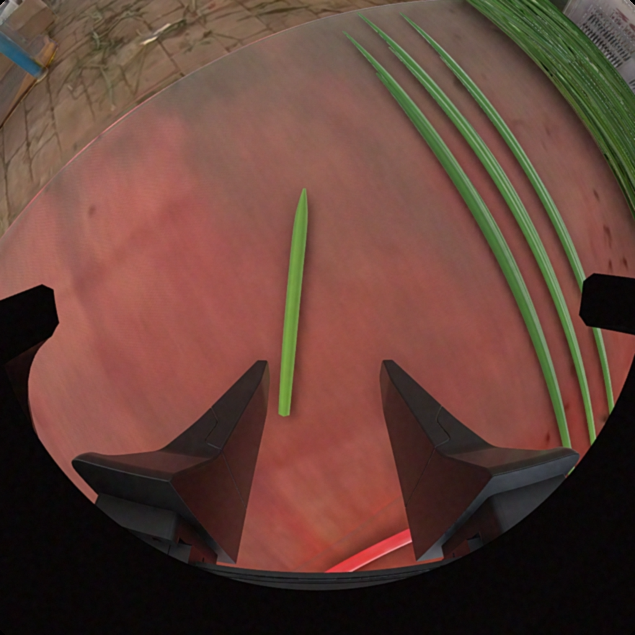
> Please estimate how far the green onion stalk located at 442,150 lies ahead of the gripper tips along its pointing axis.
about 6.8 cm
> Please say distance from gripper finger tip until the green leaf located at 286,388.
about 3.1 cm
> Looking at the gripper, is the green onion stalk located at 442,150 off to its left or its right?
right
> In gripper coordinates, how is point 82,175 offset from the fingertips?
left by 15.2 cm, up by 8.6 cm, forward by 7.3 cm
> You're looking through the wrist camera. How would you move to aim straight at point 95,369?
left by 13.2 cm, down by 2.0 cm
